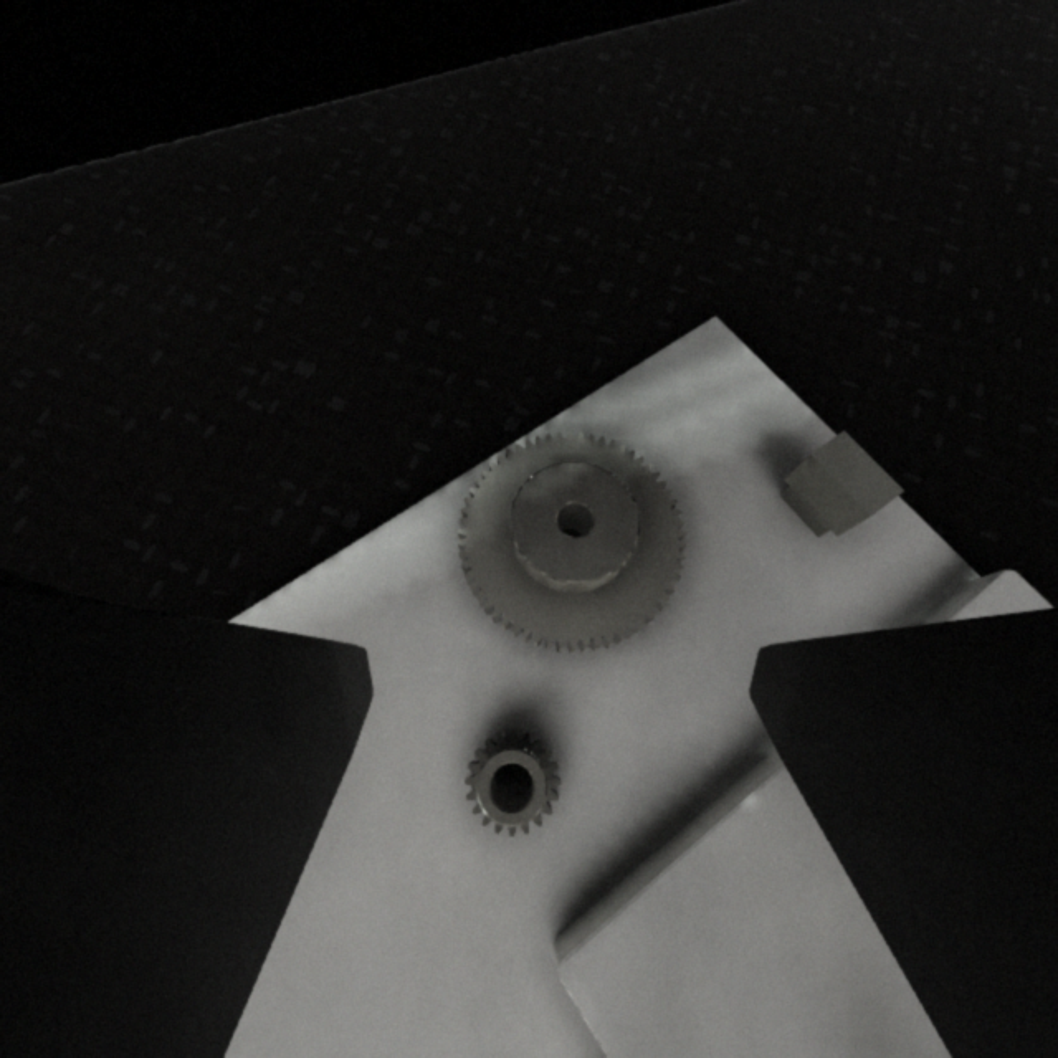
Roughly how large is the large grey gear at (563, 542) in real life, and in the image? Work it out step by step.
Real span ~ 6.2 cm
Edge pixels: (458, 542), (683, 542)
Span in the image = 683 - 458 = 225 px
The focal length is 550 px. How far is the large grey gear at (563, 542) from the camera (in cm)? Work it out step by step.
Distance = focal length * real span / span in the image = 550 * 6.2 / 225 = 15.2 cm
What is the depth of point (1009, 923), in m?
0.051
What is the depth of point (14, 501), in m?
0.170
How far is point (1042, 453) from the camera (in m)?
0.178
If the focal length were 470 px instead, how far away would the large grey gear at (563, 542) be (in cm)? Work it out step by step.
Distance = focal length * real span / span in the image = 470 * 6.2 / 225 = 13.0 cm
